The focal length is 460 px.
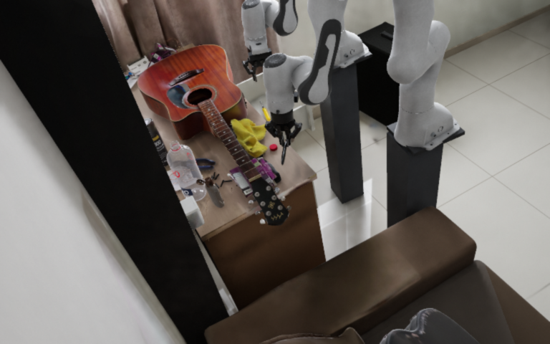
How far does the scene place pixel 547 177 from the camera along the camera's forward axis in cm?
252.7

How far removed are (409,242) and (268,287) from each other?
60.9 cm

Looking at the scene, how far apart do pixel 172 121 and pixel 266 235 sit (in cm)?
55.8

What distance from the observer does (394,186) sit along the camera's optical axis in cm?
179.3

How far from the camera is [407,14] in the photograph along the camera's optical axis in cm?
125.7

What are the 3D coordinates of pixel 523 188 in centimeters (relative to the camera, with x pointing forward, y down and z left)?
(249.8, 9.2, -135.6)

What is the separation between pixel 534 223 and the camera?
2.34m

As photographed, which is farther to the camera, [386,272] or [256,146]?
[256,146]

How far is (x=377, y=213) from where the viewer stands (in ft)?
8.30

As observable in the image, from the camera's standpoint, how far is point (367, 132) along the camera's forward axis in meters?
3.00

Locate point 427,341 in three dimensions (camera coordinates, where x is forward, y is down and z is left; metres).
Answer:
(1.178, 0.436, -0.392)

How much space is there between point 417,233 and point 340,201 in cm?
100.2

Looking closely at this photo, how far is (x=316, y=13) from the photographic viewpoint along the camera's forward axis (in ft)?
4.13

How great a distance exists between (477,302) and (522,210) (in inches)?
42.39

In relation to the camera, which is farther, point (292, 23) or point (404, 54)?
point (292, 23)

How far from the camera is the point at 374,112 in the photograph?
2.99 meters
